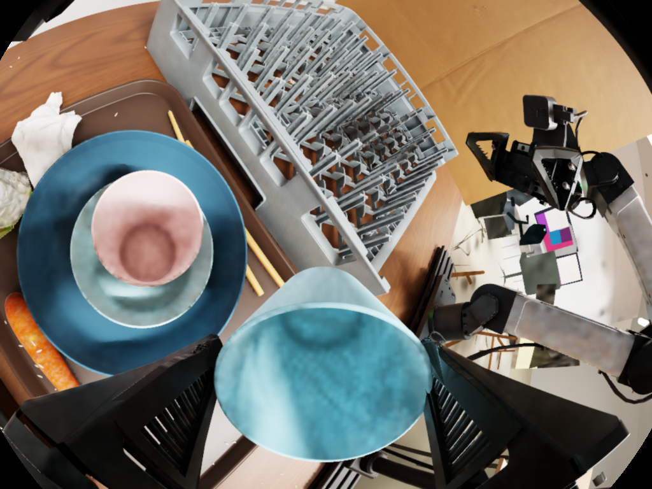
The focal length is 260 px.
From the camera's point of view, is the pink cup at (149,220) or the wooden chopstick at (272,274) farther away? the wooden chopstick
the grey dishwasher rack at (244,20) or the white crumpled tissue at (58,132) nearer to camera the white crumpled tissue
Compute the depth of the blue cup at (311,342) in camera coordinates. around 15.8 centimeters
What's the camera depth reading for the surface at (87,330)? around 14.0 centimeters
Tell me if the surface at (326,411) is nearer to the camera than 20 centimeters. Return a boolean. true
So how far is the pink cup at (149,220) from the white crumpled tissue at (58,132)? around 13.2 centimeters
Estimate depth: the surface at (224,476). around 16.6 centimeters
